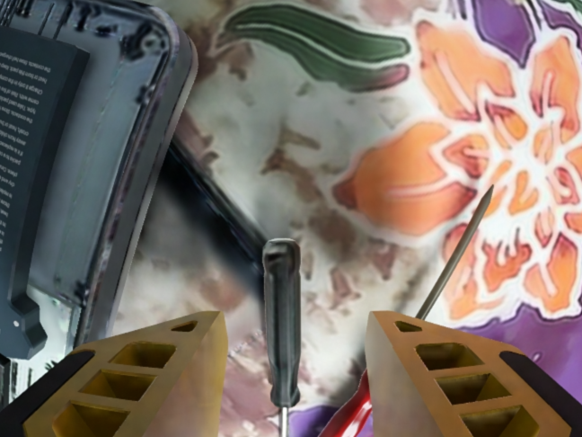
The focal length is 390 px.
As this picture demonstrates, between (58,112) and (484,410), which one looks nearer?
(484,410)

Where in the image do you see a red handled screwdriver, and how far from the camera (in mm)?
(342, 430), 104 mm

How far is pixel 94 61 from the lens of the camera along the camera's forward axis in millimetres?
80

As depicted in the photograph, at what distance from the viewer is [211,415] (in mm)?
79

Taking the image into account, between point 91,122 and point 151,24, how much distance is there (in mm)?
27

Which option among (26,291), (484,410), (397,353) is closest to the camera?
(484,410)

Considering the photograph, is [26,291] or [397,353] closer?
[397,353]

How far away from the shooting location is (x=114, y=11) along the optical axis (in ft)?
0.255

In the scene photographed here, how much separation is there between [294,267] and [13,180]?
7.4 centimetres

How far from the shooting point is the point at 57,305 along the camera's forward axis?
0.289 feet

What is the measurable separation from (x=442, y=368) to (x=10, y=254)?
105 mm

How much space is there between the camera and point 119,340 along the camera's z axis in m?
0.072

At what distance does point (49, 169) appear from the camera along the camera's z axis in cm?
8.1

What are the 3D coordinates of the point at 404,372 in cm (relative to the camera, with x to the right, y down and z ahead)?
(2.0, 2.7, 6.2)

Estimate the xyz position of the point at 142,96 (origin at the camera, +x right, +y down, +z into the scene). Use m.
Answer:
(-0.034, -0.028, 0.082)

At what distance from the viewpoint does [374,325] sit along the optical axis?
8.6cm

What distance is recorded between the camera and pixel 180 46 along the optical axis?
79 millimetres

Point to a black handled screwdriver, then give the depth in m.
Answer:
(286, 263), 0.097 m
